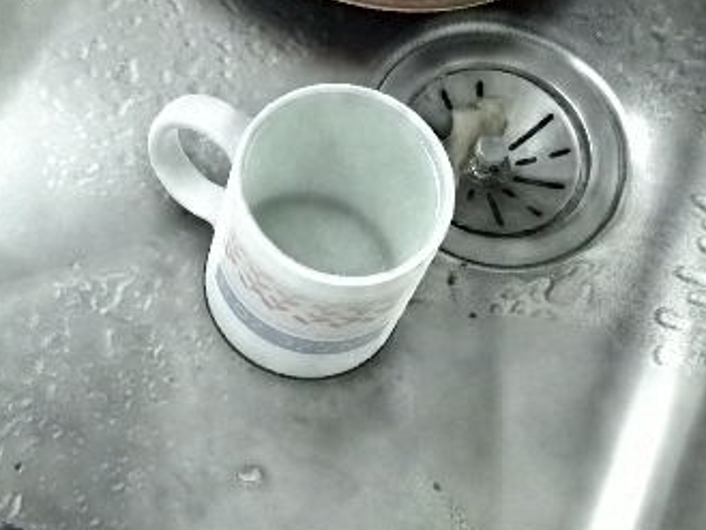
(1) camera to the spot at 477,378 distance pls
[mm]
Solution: approximately 652 mm
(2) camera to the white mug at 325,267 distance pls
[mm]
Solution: approximately 562 mm
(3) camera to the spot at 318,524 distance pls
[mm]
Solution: approximately 618 mm
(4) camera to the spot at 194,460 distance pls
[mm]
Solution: approximately 620 mm
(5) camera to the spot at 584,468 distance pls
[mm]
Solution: approximately 642 mm
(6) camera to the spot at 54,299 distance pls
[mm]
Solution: approximately 632 mm
